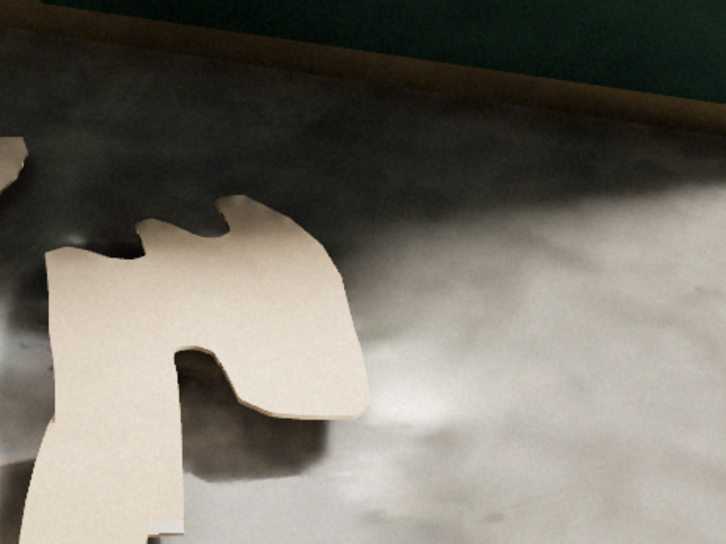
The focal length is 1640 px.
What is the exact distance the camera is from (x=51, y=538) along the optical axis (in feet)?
0.981

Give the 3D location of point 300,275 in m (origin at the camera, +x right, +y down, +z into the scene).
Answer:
(-0.015, 0.001, 0.397)

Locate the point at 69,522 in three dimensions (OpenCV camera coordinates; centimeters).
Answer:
(-5.4, 4.7, 30.2)

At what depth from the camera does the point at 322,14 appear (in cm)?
50.3

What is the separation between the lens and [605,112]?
1.664 ft

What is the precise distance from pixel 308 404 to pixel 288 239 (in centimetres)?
9.1

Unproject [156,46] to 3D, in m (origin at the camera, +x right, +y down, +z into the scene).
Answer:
(-0.067, -0.073, 0.532)

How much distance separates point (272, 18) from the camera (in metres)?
0.509

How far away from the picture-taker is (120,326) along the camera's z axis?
0.352 metres

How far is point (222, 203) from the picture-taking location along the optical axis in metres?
0.436

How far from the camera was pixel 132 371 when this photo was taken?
0.332 metres

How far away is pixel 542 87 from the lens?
505mm

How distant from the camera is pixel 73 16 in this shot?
53.0 centimetres
